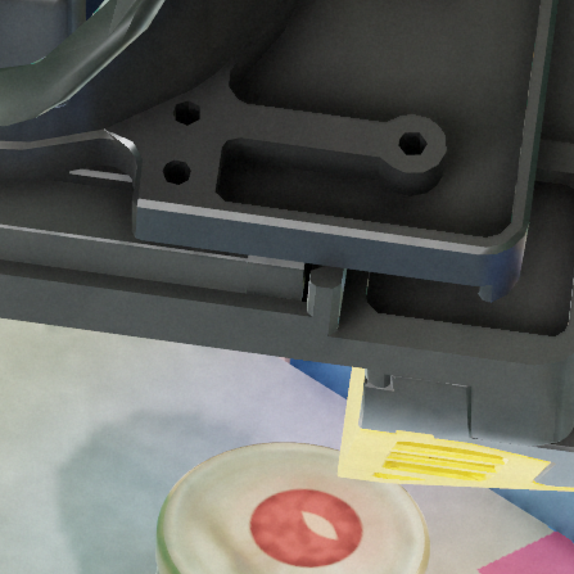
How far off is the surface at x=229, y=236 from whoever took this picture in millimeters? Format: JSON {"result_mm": 383}
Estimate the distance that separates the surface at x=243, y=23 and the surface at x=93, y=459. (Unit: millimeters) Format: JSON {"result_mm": 498}
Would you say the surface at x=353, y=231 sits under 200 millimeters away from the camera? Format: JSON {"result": false}
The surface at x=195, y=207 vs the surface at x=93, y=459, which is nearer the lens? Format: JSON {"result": "surface at x=195, y=207"}
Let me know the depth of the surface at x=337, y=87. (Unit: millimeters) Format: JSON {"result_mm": 392}
